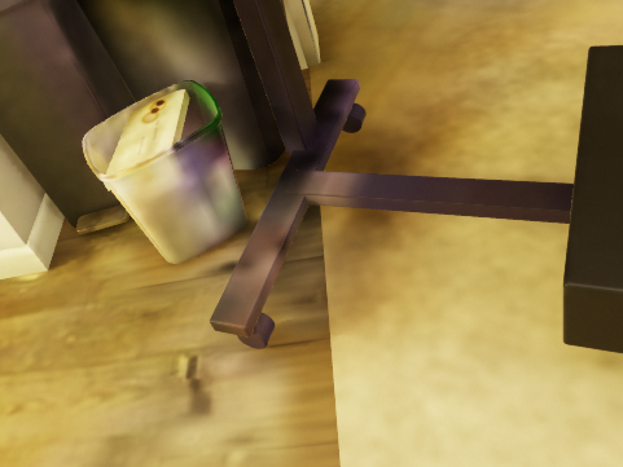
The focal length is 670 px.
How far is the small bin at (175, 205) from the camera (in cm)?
134.4
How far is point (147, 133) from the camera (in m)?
1.26
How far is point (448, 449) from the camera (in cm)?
93.5
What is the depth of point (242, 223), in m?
1.38
